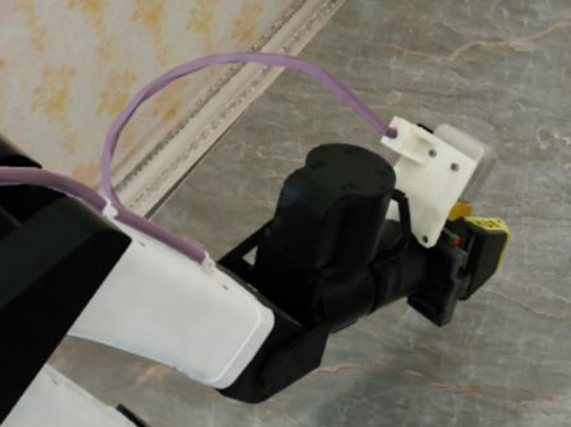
Work out whether pixel (324, 310) or pixel (62, 158) is the more distant one. pixel (62, 158)
Camera distance of pixel (71, 213) in mm? Digits only. 423
camera to pixel (384, 204) distance pls
(Unit: mm) Digits only. 631
Find the distance between pixel (361, 276) and the camera. (Unit: mm) Digits only. 680
